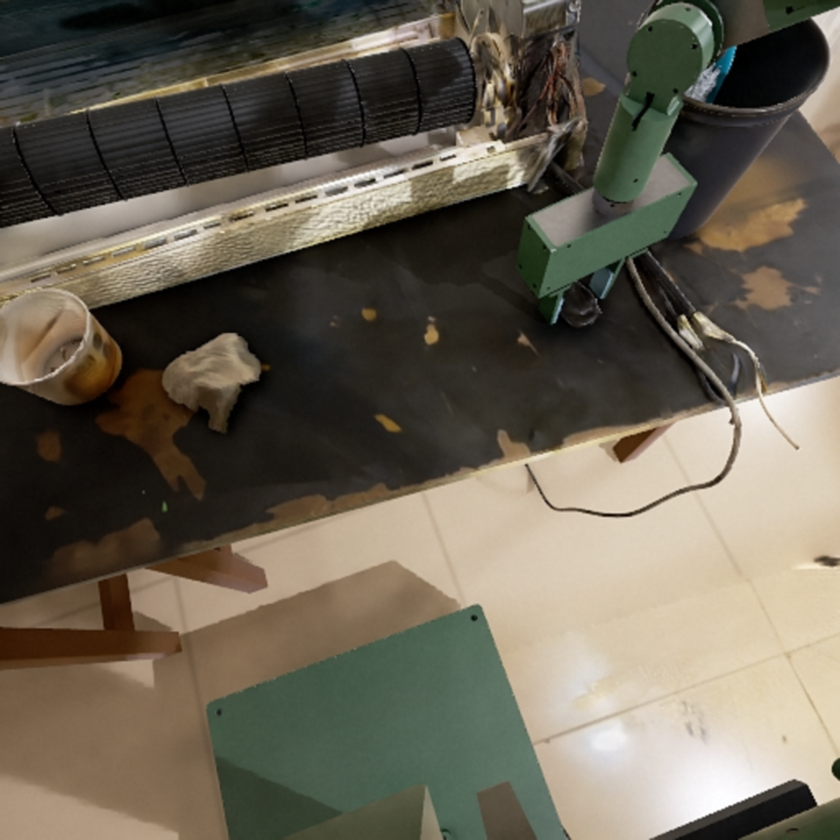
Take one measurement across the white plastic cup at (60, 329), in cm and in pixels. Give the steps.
True size ≈ 12.1 cm
Edges: (60, 288), (60, 403)
Size in the image = 403 - 288 = 115 px
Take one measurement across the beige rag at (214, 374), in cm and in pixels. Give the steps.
True size ≈ 9.7 cm
Edges: (189, 408), (242, 339)
Size in the image = sqrt((242 - 189)^2 + (408 - 339)^2) = 87 px
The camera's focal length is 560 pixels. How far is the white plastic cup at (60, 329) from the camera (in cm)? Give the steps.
Distance from the camera = focal length * true size / size in the image = 560 * 12.1 / 115 = 58.9 cm
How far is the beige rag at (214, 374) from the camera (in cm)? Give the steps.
Distance from the camera = focal length * true size / size in the image = 560 * 9.7 / 87 = 62.4 cm
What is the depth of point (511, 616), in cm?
123.5
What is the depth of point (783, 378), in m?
0.614
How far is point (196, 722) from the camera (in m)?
1.179
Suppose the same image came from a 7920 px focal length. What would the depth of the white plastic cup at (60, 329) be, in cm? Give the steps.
Distance from the camera = focal length * true size / size in the image = 7920 * 12.1 / 115 = 833.3 cm
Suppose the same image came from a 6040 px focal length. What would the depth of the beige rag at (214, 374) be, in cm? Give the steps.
Distance from the camera = focal length * true size / size in the image = 6040 * 9.7 / 87 = 673.4 cm
